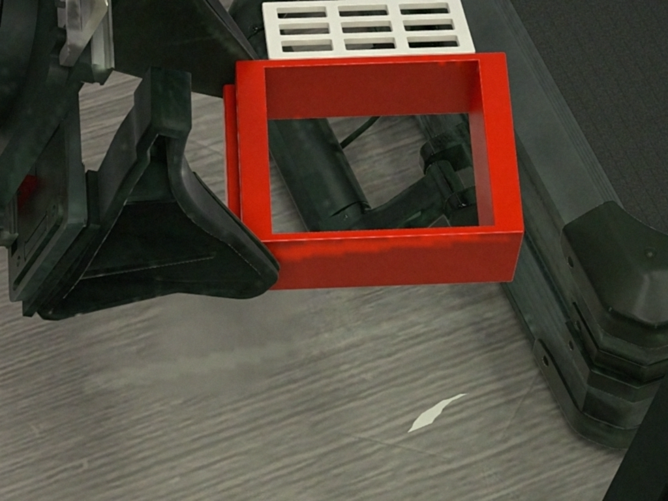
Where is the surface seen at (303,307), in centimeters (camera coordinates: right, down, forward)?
(-1.1, 2.2, 102.3)

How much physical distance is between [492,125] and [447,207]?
148 mm

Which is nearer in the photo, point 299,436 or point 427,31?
point 427,31

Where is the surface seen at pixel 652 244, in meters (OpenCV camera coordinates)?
(0.109, -0.002, 0.931)

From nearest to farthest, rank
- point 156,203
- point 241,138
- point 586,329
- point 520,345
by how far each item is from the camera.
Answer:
point 156,203 < point 241,138 < point 586,329 < point 520,345

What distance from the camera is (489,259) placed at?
0.84m

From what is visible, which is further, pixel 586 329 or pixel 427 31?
pixel 586 329

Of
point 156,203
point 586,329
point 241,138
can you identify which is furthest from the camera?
point 586,329

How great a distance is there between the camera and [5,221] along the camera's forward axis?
79.5 cm

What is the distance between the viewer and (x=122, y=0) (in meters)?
0.83

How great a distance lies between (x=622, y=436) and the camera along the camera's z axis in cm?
97.9

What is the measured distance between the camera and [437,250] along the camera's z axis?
2.744ft

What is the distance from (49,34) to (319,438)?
287 mm

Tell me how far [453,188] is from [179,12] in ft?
0.63

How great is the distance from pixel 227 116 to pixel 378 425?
7.19 inches

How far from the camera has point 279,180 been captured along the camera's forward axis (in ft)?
3.46

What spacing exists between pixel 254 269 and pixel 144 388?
184mm

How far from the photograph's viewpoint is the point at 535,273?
3.222 feet

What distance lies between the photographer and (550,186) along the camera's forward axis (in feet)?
3.12

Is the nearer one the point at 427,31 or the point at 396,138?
the point at 427,31

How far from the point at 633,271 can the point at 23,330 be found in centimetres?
23.5

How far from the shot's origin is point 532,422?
1.00m

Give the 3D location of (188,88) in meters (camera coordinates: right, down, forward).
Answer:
(-0.040, -0.044, 0.738)
